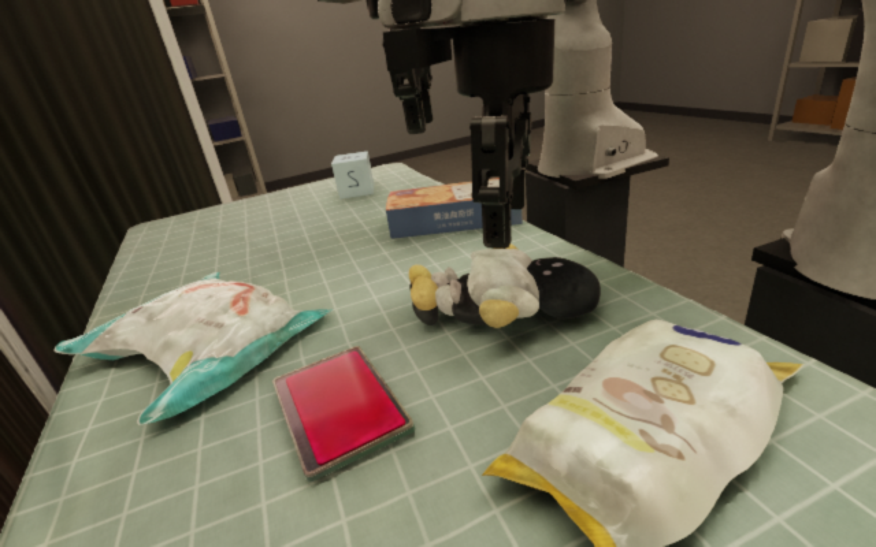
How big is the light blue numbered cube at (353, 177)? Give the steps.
Actual span ≈ 8.8 cm
Edge pixels: (349, 154), (357, 196)
Span in pixels = √((357 − 349)² + (196 − 154)²) = 43 px
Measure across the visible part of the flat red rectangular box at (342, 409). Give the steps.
Actual span ≈ 8.4 cm
Edge pixels: (289, 431), (391, 390)
Span in pixels = √((391 − 289)² + (431 − 390)²) = 110 px
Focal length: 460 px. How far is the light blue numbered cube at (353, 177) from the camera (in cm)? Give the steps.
Distance from the camera = focal length × actual span ÷ span in pixels = 460 × 8.8 ÷ 43 = 94.1 cm
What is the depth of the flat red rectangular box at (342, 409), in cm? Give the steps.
Distance from the camera = focal length × actual span ÷ span in pixels = 460 × 8.4 ÷ 110 = 35.1 cm
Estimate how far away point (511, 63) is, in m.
0.316
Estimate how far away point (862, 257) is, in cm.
41.2
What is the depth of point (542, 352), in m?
0.417
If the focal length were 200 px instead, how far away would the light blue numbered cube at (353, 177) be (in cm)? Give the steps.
Distance from the camera = focal length × actual span ÷ span in pixels = 200 × 8.8 ÷ 43 = 40.9 cm
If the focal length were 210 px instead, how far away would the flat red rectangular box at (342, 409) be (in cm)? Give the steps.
Distance from the camera = focal length × actual span ÷ span in pixels = 210 × 8.4 ÷ 110 = 16.0 cm
